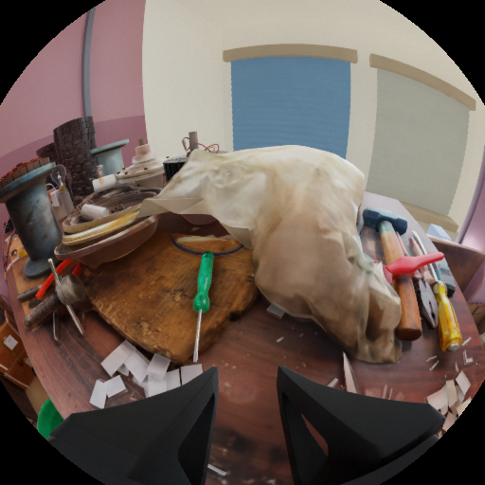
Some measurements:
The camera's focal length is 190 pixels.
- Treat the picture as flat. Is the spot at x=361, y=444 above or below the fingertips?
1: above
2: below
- 2: below
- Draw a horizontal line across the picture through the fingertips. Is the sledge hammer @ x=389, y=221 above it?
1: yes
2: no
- 1: yes
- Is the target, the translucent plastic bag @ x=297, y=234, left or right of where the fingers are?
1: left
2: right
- 2: right
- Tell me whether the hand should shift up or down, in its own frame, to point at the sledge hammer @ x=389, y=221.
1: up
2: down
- 1: up
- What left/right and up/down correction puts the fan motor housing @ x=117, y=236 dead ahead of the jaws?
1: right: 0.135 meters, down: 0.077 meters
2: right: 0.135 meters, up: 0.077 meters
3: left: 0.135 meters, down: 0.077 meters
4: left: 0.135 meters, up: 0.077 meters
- 4: left: 0.135 meters, up: 0.077 meters
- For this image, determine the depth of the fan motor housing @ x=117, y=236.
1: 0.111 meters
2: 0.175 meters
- 2: 0.175 meters
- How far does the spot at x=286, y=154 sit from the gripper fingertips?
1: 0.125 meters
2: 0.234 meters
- 2: 0.234 meters
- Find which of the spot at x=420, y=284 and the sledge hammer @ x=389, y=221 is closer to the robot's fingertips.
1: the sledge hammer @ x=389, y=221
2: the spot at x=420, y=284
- 2: the spot at x=420, y=284
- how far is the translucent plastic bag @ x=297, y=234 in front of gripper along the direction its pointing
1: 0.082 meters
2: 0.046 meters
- 1: 0.082 meters
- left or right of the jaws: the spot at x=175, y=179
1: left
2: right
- 1: left
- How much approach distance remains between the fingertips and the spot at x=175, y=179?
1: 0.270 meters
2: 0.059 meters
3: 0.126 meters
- 3: 0.126 meters
